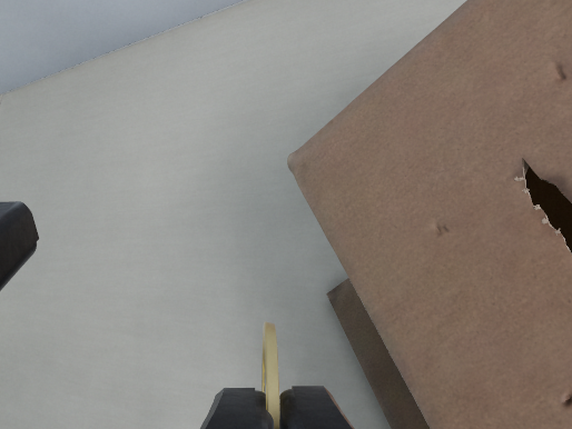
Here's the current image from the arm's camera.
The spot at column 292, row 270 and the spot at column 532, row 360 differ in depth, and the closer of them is the spot at column 532, row 360.
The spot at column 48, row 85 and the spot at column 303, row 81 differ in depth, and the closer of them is the spot at column 303, row 81.
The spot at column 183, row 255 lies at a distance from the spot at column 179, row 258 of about 0.004 m.
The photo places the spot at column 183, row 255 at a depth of 0.433 m.
